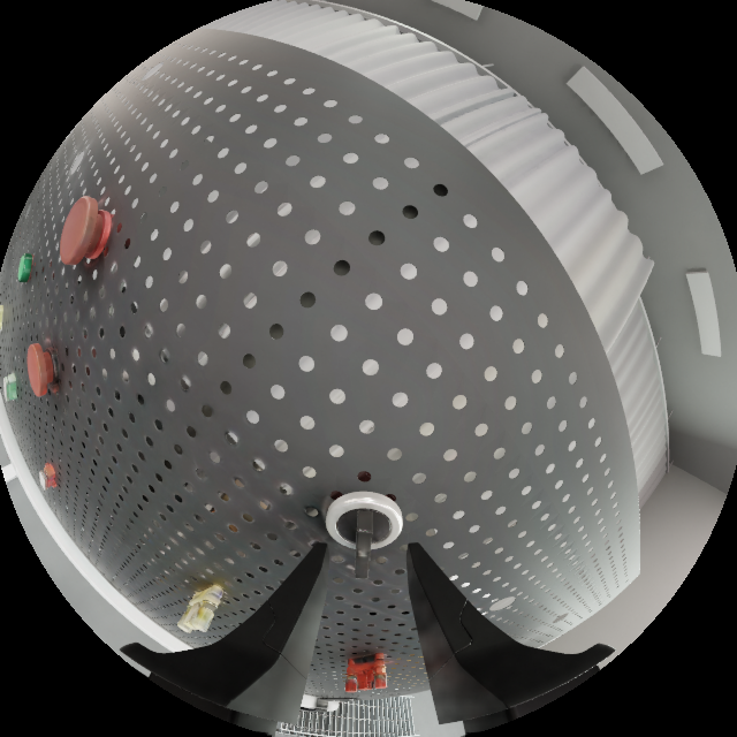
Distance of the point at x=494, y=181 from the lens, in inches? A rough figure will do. About 3 in.
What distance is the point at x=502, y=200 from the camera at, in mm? About 79 mm.
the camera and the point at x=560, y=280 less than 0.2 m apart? Yes.
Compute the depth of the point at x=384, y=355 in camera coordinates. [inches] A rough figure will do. About 4 in.
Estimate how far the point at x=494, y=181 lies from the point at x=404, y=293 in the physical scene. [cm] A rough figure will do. About 6 cm.
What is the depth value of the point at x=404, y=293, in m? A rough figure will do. About 0.09 m.
